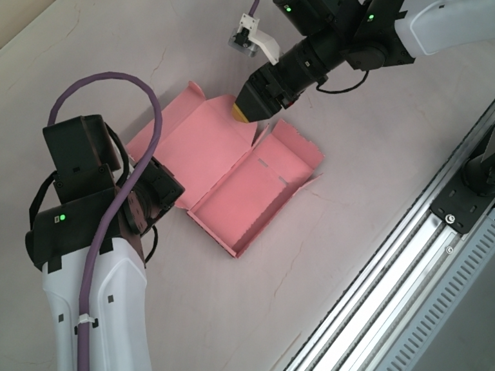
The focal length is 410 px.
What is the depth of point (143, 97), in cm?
70.5
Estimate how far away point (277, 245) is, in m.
0.650
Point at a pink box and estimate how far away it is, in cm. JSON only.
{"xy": [206, 130], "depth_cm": 63.1}
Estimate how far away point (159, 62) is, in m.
0.721
